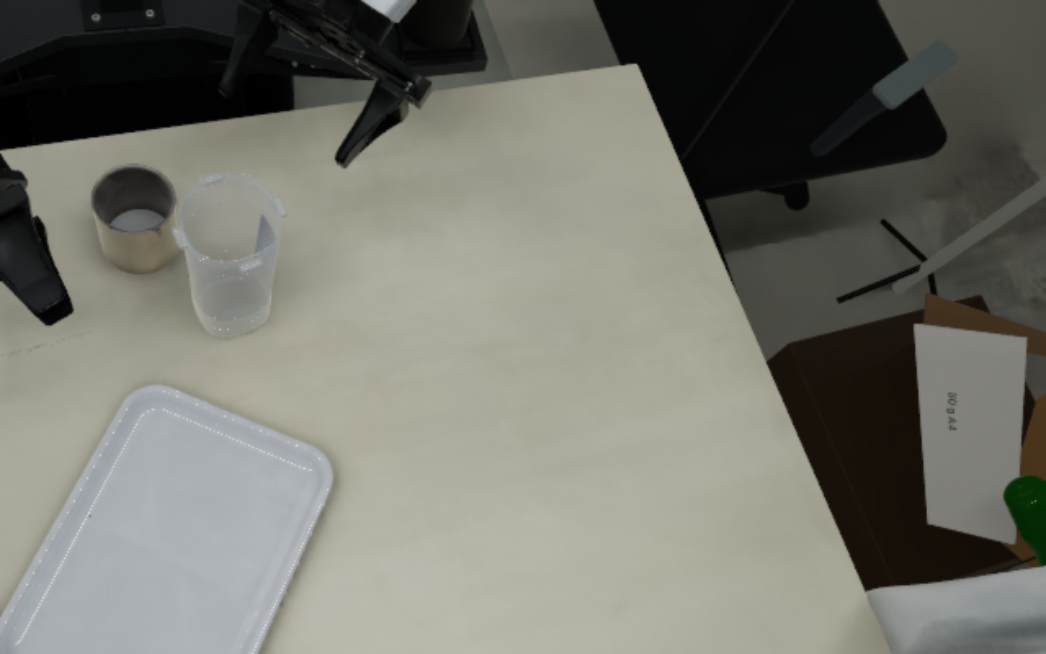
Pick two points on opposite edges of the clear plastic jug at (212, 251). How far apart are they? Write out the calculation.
Actual size ~ 8.1 cm
Edges: (178, 245), (276, 263)
Apparent size = sqrt((276 - 178)**2 + (263 - 245)**2) = 100 px
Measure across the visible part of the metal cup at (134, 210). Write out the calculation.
Actual size ~ 10.3 cm
Edges: (131, 163), (139, 274)
Apparent size = sqrt((139 - 131)**2 + (274 - 163)**2) = 111 px
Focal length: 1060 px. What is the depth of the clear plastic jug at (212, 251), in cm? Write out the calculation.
Depth = focal length * actual size / apparent size = 1060 * 8.1 / 100 = 85.9 cm
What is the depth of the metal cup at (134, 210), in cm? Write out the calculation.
Depth = focal length * actual size / apparent size = 1060 * 10.3 / 111 = 98.4 cm
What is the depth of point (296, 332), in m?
0.997
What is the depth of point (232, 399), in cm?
95.7
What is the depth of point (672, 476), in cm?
103.2
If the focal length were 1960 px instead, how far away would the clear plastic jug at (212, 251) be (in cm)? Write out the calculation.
Depth = focal length * actual size / apparent size = 1960 * 8.1 / 100 = 158.8 cm
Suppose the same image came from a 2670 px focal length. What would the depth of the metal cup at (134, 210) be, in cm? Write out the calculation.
Depth = focal length * actual size / apparent size = 2670 * 10.3 / 111 = 247.8 cm
